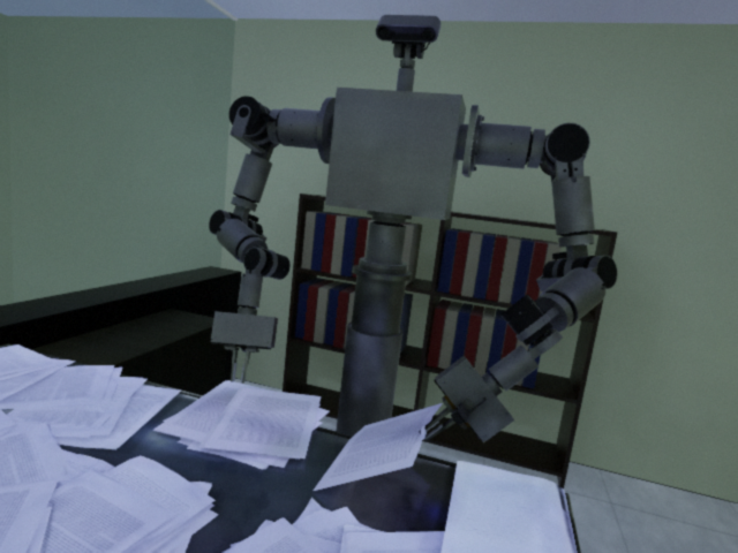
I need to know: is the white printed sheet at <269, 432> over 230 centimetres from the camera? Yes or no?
No

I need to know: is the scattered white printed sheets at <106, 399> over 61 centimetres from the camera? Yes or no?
Yes

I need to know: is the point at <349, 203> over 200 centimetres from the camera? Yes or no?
No

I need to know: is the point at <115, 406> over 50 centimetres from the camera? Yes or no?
Yes

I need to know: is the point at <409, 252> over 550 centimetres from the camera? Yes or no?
No

